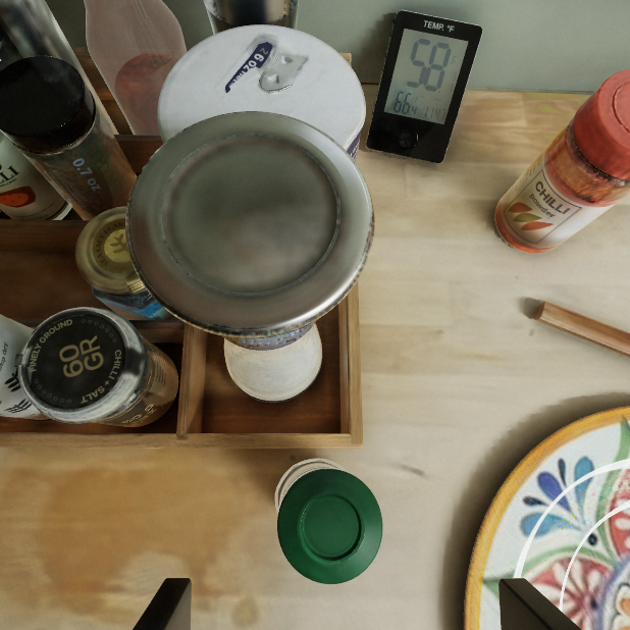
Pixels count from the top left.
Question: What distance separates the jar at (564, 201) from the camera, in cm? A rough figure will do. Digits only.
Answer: 28

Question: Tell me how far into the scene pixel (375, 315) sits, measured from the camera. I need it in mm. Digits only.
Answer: 318

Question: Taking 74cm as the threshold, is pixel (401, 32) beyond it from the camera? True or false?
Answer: false

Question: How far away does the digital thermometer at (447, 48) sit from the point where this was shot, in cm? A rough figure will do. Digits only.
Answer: 31

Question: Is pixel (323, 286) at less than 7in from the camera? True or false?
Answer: true

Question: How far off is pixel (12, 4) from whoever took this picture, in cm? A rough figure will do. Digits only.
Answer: 21

